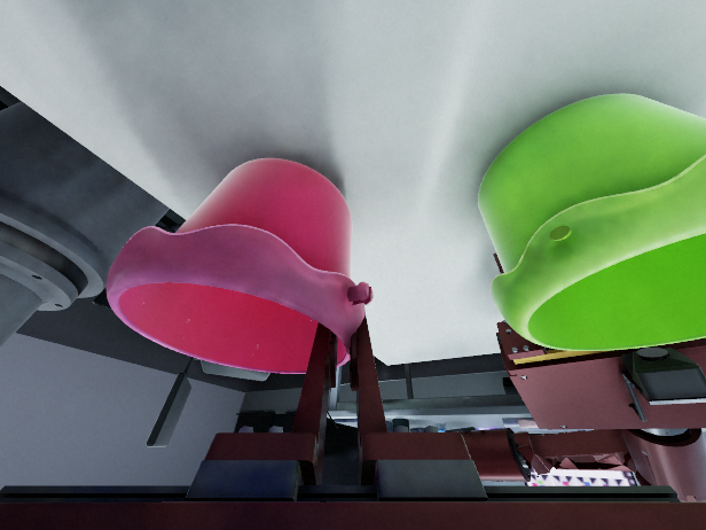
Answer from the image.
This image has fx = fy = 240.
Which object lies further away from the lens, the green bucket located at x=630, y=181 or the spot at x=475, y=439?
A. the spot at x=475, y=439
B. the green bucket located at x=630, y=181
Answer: A
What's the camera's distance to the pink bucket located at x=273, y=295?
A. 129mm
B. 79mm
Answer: B
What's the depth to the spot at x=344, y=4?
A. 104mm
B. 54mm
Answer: A
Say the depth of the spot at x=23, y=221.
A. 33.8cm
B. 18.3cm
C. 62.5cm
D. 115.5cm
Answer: B
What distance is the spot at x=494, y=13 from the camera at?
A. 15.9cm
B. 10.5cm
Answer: B
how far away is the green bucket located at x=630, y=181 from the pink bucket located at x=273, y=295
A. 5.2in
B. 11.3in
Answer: A
